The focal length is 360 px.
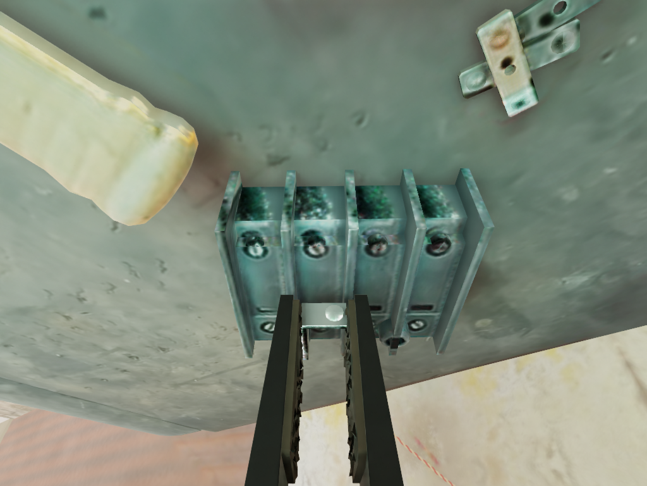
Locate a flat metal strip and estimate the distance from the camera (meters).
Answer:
(560,38), 0.091 meters

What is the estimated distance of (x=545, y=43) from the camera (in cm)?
9.2

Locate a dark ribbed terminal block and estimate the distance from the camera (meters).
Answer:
(345, 240), 0.122 meters

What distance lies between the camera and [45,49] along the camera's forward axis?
8.1 centimetres

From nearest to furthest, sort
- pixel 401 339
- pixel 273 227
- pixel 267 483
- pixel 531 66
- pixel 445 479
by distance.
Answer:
pixel 267 483 → pixel 531 66 → pixel 273 227 → pixel 401 339 → pixel 445 479

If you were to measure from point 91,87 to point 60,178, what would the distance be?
2.4 cm

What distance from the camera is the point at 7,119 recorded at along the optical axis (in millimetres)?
78

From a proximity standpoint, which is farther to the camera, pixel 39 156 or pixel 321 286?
pixel 321 286

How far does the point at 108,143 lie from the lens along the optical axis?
0.276ft

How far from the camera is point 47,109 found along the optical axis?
0.260 ft

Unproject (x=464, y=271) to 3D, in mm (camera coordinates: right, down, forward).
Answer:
(48, 10, 122)

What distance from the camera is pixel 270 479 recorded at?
7.7 centimetres

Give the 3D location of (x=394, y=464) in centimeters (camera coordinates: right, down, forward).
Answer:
(1.6, 4.9, 7.9)

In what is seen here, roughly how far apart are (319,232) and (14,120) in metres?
0.083

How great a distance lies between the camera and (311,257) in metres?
0.124

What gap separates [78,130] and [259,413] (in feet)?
0.259

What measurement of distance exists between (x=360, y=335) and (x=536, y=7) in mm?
95

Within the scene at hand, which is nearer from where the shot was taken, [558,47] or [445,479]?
[558,47]

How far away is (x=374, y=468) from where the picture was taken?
0.078 meters
